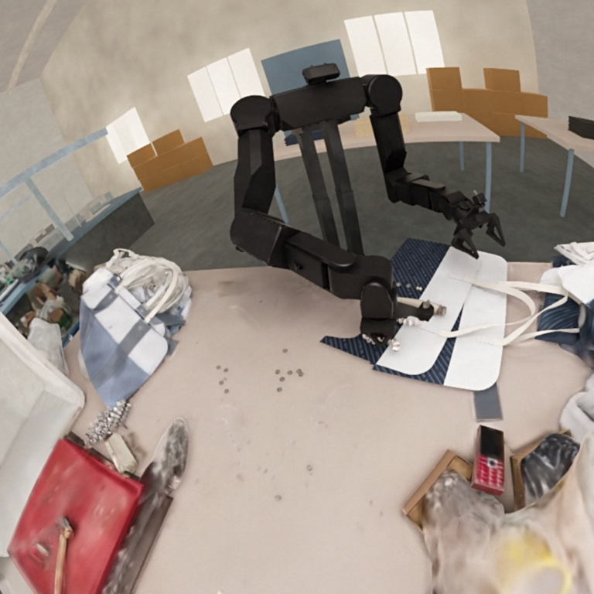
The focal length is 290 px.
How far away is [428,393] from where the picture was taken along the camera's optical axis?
1.713 feet

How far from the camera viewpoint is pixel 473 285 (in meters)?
0.685

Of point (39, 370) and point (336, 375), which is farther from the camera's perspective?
point (39, 370)

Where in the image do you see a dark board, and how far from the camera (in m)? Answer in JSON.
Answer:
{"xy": [131, 574], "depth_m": 0.324}

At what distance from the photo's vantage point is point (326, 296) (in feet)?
2.703

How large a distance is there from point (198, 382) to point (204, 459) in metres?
0.221

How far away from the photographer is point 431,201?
75.4 centimetres

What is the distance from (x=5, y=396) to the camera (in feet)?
2.203

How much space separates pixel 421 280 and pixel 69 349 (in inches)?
55.66

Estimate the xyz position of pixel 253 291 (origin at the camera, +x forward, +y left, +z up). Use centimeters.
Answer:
(93.6, 14.2, 1.6)

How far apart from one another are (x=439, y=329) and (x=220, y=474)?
1.892ft

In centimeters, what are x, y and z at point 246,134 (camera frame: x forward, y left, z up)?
(67.2, 13.3, 42.8)

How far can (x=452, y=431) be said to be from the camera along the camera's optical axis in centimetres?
44.7

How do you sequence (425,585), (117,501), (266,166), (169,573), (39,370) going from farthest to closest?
1. (39,370)
2. (266,166)
3. (117,501)
4. (169,573)
5. (425,585)

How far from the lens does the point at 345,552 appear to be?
0.340 m

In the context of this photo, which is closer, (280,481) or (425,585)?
(425,585)

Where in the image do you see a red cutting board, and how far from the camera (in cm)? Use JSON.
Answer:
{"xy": [80, 486], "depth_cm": 46.8}

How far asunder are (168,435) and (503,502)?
69.2 cm

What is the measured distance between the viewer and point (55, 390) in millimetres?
804
